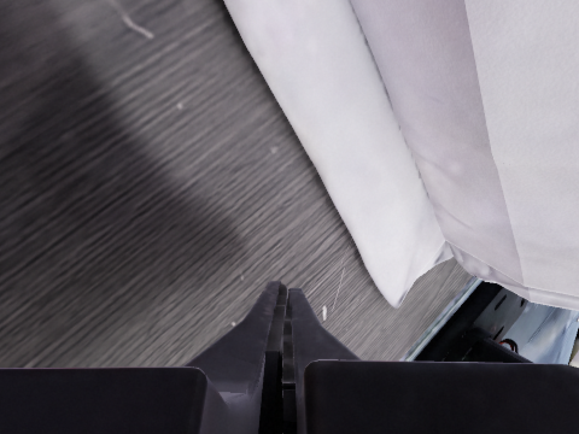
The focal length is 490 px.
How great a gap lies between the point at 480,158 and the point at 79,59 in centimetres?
12.2

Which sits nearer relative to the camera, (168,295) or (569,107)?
(569,107)

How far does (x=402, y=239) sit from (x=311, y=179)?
0.236 ft

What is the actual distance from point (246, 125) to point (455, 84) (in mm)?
61

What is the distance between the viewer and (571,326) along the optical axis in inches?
24.96

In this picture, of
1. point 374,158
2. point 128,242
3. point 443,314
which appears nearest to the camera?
point 128,242

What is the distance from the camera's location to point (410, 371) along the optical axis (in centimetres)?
3.6

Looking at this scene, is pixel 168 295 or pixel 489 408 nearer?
pixel 489 408

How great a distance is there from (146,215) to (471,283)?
265 mm

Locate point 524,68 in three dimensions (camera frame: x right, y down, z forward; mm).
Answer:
(57, -36, 121)

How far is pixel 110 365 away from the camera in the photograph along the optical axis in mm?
148

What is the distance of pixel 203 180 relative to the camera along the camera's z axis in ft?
0.482

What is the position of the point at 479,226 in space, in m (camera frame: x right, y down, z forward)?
(0.081, 0.004, 0.210)

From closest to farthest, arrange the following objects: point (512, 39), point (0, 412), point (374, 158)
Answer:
point (0, 412) → point (512, 39) → point (374, 158)

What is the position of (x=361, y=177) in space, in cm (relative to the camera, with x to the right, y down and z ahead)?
(2.8, -1.5, 19.0)

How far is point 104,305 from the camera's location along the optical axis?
0.139 m

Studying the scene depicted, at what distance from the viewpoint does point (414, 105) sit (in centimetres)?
16.9

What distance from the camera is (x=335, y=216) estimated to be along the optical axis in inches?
7.83

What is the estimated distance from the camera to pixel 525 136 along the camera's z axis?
0.138 meters

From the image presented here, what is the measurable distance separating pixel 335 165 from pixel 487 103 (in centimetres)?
5.8

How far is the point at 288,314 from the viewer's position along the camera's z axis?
12.3 centimetres

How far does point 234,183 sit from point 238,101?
0.084 feet
